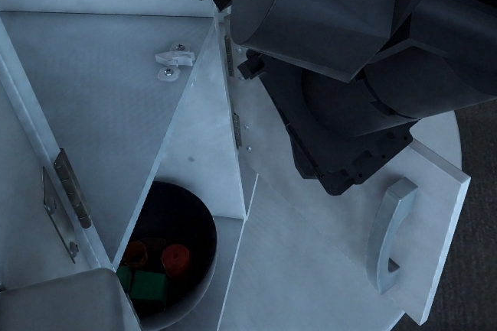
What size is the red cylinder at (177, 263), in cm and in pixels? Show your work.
Physical size ~ 4.0 cm
Edges: (171, 245), (184, 280)
Size in pixels = sqrt((184 - 171)**2 + (280 - 245)**2) = 37 px
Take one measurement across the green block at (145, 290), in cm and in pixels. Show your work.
Physical size ~ 3.7 cm
Edges: (131, 288), (167, 293)
Size in pixels = sqrt((167 - 131)**2 + (293 - 288)**2) = 36 px
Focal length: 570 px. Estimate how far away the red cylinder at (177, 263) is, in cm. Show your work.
Depth = focal length * physical size / size in pixels = 570 * 4.0 / 37 = 61.6 cm
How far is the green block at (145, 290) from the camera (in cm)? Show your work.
Depth = focal length * physical size / size in pixels = 570 * 3.7 / 36 = 58.6 cm
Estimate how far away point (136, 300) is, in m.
0.588
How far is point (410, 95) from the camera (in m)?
0.248
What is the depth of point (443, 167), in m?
0.346
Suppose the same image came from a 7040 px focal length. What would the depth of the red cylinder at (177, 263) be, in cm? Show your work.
Depth = focal length * physical size / size in pixels = 7040 * 4.0 / 37 = 761.1 cm
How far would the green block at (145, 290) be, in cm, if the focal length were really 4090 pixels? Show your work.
Depth = focal length * physical size / size in pixels = 4090 * 3.7 / 36 = 420.4 cm
